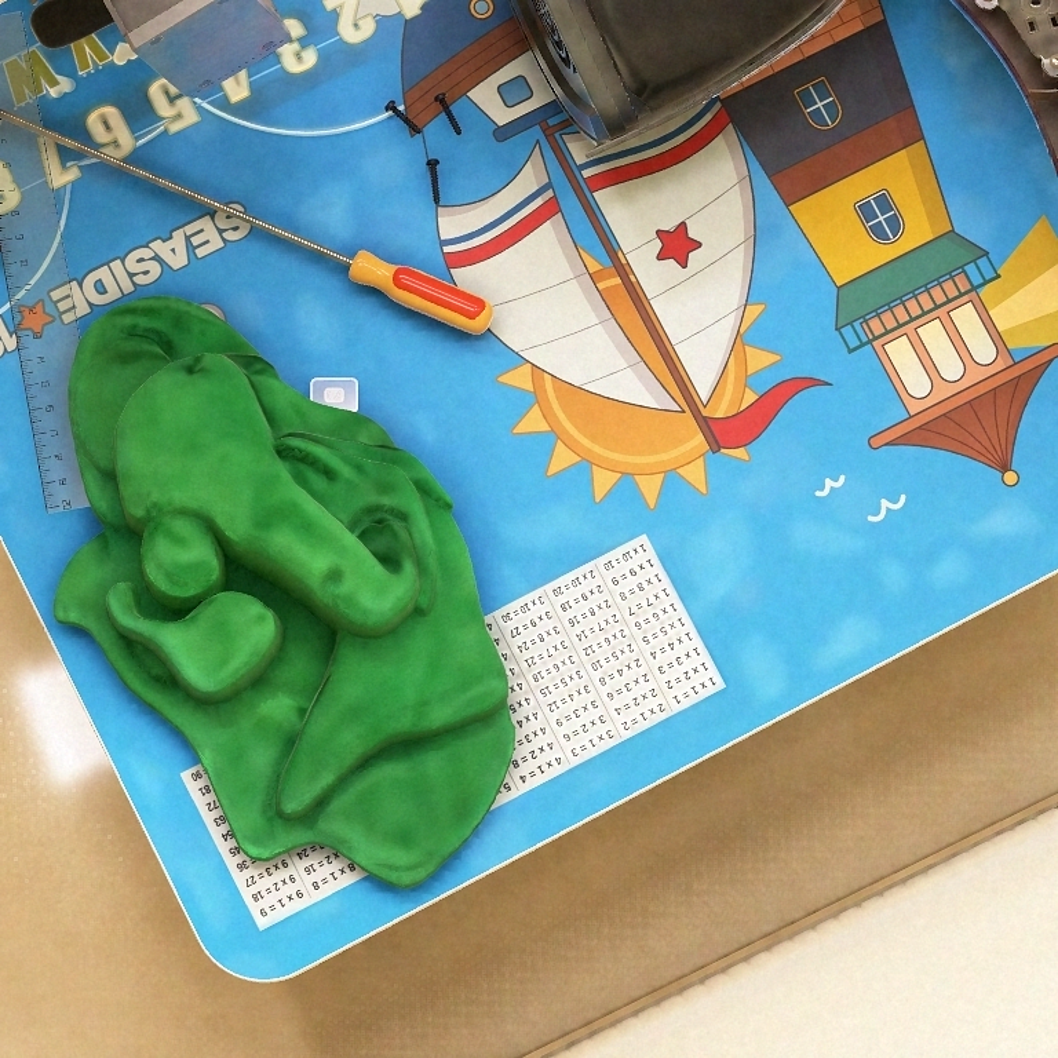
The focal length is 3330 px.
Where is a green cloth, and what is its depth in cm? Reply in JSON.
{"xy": [230, 604], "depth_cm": 127.5}
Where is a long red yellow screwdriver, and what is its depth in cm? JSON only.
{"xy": [441, 307], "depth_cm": 131.9}
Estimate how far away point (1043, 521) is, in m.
1.330
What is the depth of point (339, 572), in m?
1.261
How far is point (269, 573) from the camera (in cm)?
128.7
